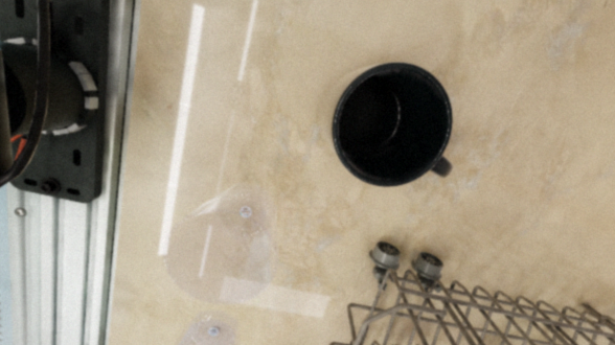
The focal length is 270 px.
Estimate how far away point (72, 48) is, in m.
0.215
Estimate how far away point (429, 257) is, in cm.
31.1
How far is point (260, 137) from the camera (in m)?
0.262
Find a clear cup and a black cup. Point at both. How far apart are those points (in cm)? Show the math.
Clear cup: pixel (226, 242), depth ~ 27.0 cm
Black cup: pixel (363, 117), depth ~ 25.8 cm
Offset across the image ~ 18.2 cm
Depth offset = 27.0 - 25.8 = 1.2 cm
Total distance = sqrt(offset across the image**2 + depth offset**2) = sqrt(18.2**2 + 1.2**2) = 18.2 cm
